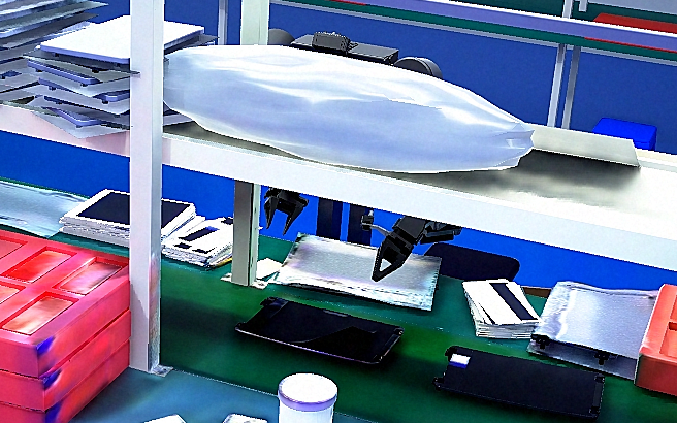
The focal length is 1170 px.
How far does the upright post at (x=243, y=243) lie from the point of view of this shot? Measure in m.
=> 2.8 m.
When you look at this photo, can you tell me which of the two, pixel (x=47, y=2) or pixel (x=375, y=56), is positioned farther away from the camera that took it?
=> Pixel (x=375, y=56).
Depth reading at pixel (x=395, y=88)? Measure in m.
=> 2.1 m.
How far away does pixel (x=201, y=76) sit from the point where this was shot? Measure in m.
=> 2.2 m.
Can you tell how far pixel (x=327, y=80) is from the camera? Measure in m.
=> 2.1 m.
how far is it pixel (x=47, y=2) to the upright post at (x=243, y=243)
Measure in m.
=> 0.7 m.
